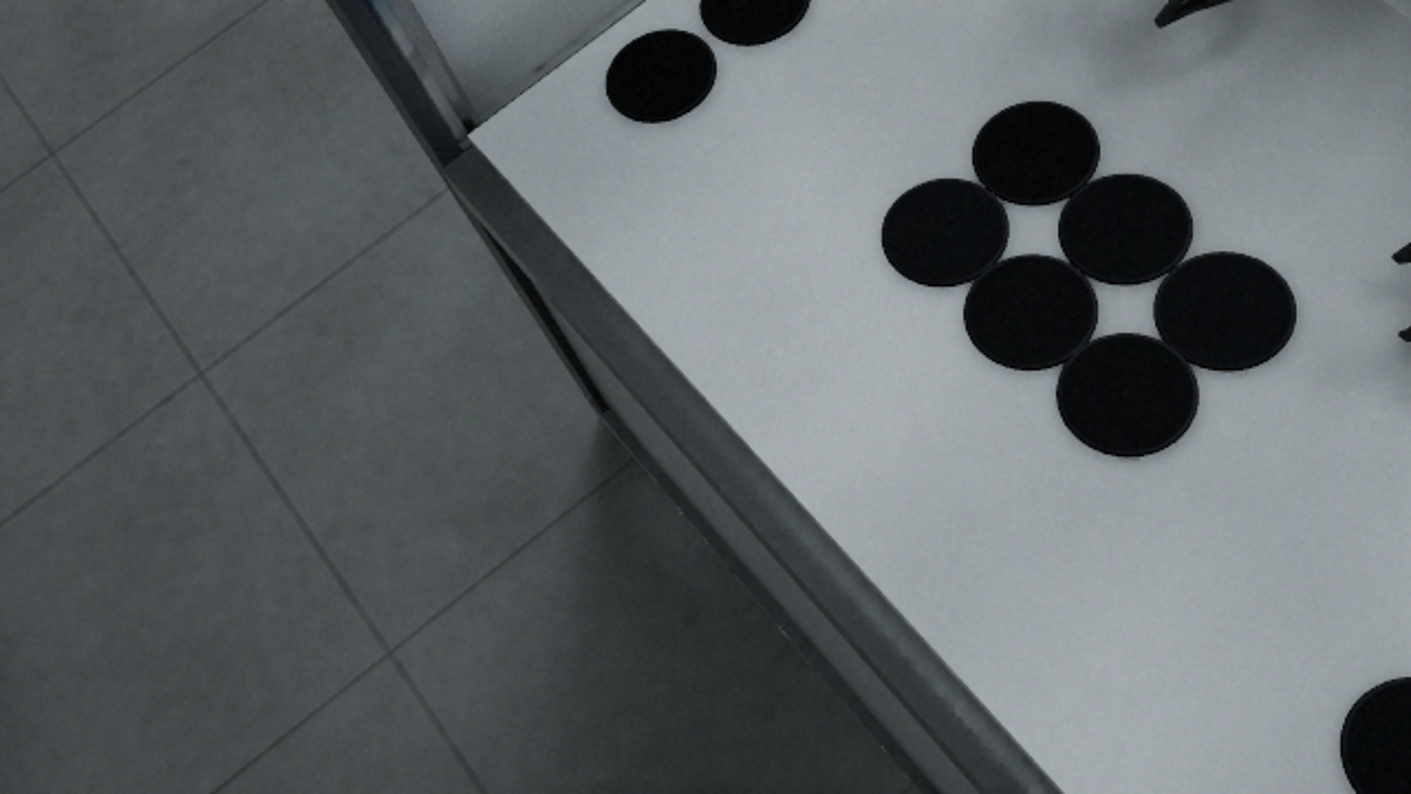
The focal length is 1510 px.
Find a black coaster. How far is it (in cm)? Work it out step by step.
Position in the image: (1032, 166)
Edges: (972, 154), (1100, 154)
Span in pixels = 1100 - 972 = 128 px
Real span ≈ 11.2 cm
Distance from the camera = focal length × real span / span in pixels = 1510 × 11.2 / 128 = 132.1 cm
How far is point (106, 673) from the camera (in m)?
2.176
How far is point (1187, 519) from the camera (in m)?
1.186
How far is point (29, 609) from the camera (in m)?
2.252
